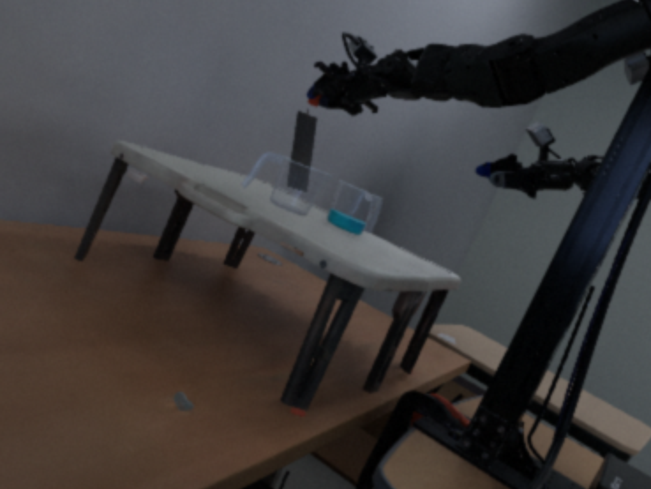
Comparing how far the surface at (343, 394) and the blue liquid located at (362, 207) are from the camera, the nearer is the surface at (343, 394).
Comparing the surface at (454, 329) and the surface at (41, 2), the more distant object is the surface at (454, 329).
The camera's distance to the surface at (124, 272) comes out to 112.9cm.
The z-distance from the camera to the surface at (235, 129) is 163.2cm.
